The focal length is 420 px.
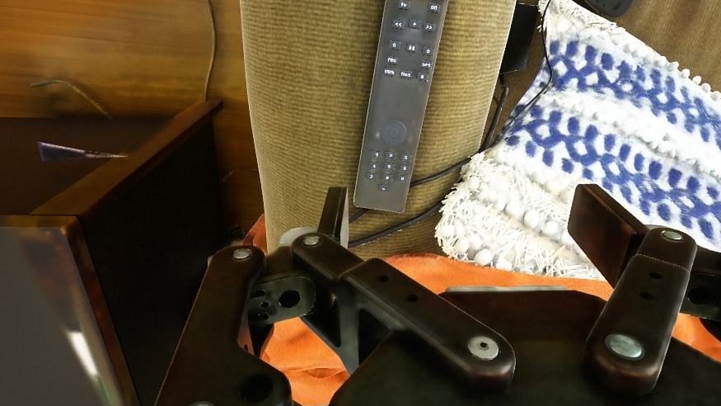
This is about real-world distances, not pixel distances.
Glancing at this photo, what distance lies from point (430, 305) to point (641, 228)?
0.08 m

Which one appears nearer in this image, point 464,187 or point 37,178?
point 464,187

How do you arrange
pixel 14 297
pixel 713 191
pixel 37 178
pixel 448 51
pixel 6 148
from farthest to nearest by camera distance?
pixel 6 148
pixel 37 178
pixel 14 297
pixel 713 191
pixel 448 51

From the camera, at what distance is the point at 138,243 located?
66.8 cm

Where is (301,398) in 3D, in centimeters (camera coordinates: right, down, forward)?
(-6.9, 23.3, 50.1)

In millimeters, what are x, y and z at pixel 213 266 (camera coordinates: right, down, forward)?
(-38, 16, 109)

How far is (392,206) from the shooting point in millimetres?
358

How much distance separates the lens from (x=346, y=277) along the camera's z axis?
0.10 m

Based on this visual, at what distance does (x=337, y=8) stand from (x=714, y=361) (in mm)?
308

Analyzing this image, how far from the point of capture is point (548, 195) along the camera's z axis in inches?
14.93

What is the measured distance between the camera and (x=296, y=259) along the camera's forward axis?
0.12 metres

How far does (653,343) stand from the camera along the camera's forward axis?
0.246ft

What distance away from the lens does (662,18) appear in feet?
1.83

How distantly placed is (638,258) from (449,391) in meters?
0.06

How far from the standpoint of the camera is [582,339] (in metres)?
0.09

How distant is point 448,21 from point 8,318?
634 mm
